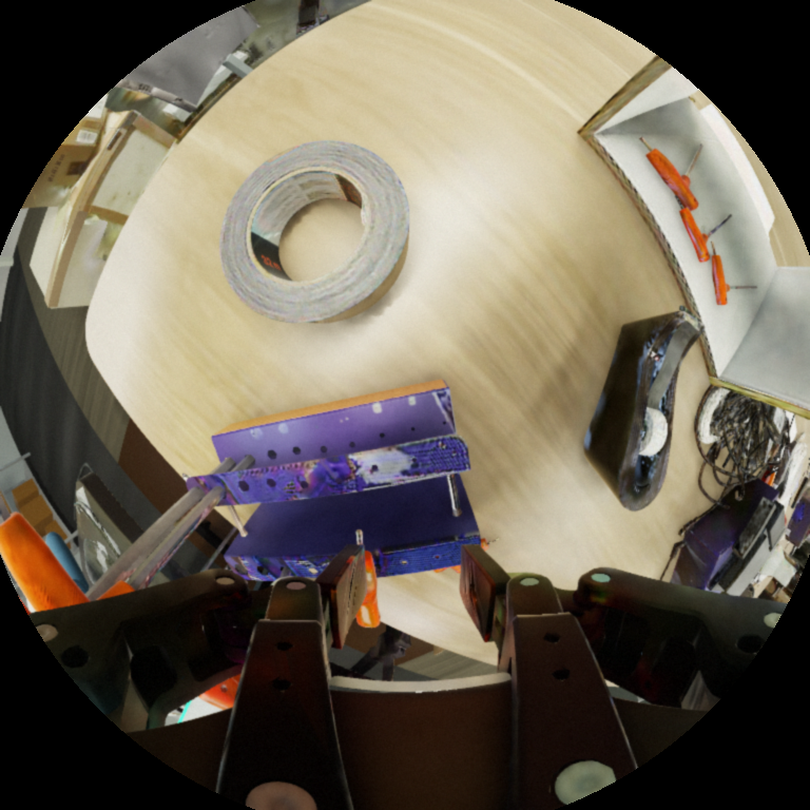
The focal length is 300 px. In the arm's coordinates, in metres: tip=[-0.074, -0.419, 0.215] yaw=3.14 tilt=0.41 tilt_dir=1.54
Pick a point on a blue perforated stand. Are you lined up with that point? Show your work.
Blue perforated stand: pixel (394, 434)
Spot straight below the gripper: (410, 439)
Gap right in the picture: about -0.011 m
Gap up in the picture: about 0.016 m
Picture right, in the arm's axes = (cos(yaw), sin(yaw)) = (cos(3.14), sin(3.14)) = (-1.000, 0.002)
Picture up, in the arm's axes = (-sin(yaw), cos(yaw)) = (-0.002, -1.000)
Move = gap right * picture right + gap up * picture up = -0.011 * (-1.000, 0.002) + 0.016 * (-0.002, -1.000) = (0.011, -0.016) m
Target = tip + move = (-0.074, -0.419) + (0.011, -0.016) = (-0.063, -0.435) m
Distance to move = sqrt(0.011^2 + (-0.016)^2) = 0.019 m
Lined up (within 0.02 m)? 0.019 < 0.02, so yes
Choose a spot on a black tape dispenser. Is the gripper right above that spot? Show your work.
Black tape dispenser: pixel (649, 349)
Spot straight below the gripper: (410, 439)
Gap right in the picture: about 0.180 m
Gap up in the picture: about 0.084 m
Picture right, in the arm's axes = (cos(yaw), sin(yaw)) = (cos(3.14), sin(3.14)) = (-1.000, 0.002)
Picture up, in the arm's axes = (-sin(yaw), cos(yaw)) = (-0.002, -1.000)
Move = gap right * picture right + gap up * picture up = 0.180 * (-1.000, 0.002) + 0.084 * (-0.002, -1.000) = (-0.180, -0.084) m
Target = tip + move = (-0.074, -0.419) + (-0.180, -0.084) = (-0.254, -0.503) m
Distance to move = sqrt((-0.180)^2 + (-0.084)^2) = 0.199 m
Lined up (within 0.02 m)? 0.199 >= 0.02, so no
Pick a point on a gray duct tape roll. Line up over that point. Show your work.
Gray duct tape roll: pixel (378, 265)
Spot straight below the gripper: (410, 439)
Gap right in the picture: about -0.020 m
Gap up in the picture: about 0.124 m
Picture right, in the arm's axes = (cos(yaw), sin(yaw)) = (cos(3.14), sin(3.14)) = (-1.000, 0.002)
Picture up, in the arm's axes = (-sin(yaw), cos(yaw)) = (-0.002, -1.000)
Move = gap right * picture right + gap up * picture up = -0.020 * (-1.000, 0.002) + 0.124 * (-0.002, -1.000) = (0.020, -0.124) m
Target = tip + move = (-0.074, -0.419) + (0.020, -0.124) = (-0.054, -0.543) m
Distance to move = sqrt(0.020^2 + (-0.124)^2) = 0.126 m
Lined up before moving (within 0.02 m)? 0.126 >= 0.02, so no
